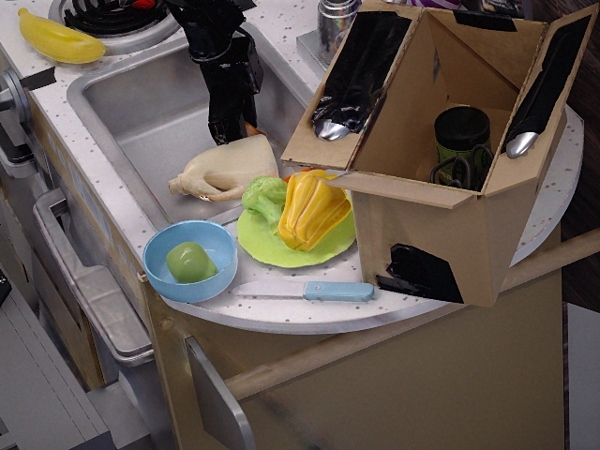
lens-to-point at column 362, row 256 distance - 1.4 metres.
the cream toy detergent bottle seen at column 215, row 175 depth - 1.6 metres.
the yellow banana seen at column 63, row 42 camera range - 1.7 metres.
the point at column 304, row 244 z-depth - 1.5 metres.
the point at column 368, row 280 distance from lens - 1.4 metres.
